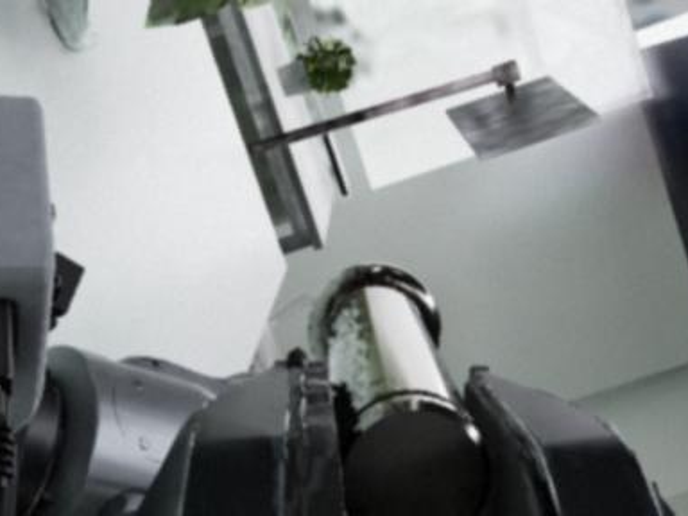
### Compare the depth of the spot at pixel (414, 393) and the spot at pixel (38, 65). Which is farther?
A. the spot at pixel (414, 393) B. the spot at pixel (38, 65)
B

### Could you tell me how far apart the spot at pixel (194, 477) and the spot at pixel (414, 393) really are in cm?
2.2cm

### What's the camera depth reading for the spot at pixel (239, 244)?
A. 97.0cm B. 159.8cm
B

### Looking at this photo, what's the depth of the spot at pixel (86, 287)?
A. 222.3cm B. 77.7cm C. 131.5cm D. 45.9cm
B

